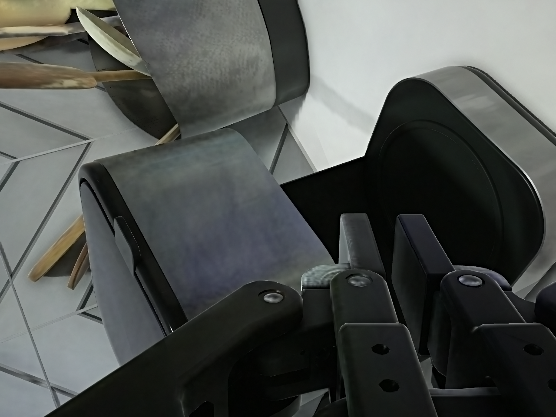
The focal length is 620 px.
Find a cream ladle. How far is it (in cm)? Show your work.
Location: (125, 50)
Endpoints: (77, 16), (144, 64)
Size in pixels = √((144 − 77)² + (64 − 16)²) = 82 px
Physical size ≈ 6.4 cm
Depth = focal length × physical size / size in pixels = 620 × 6.4 / 82 = 48.4 cm
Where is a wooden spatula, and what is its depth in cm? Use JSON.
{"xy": [52, 76], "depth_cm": 44.5}
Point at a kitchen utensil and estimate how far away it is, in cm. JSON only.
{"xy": [17, 31], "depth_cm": 50.7}
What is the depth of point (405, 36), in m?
0.440
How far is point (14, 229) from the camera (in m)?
0.504
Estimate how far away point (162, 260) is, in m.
0.256
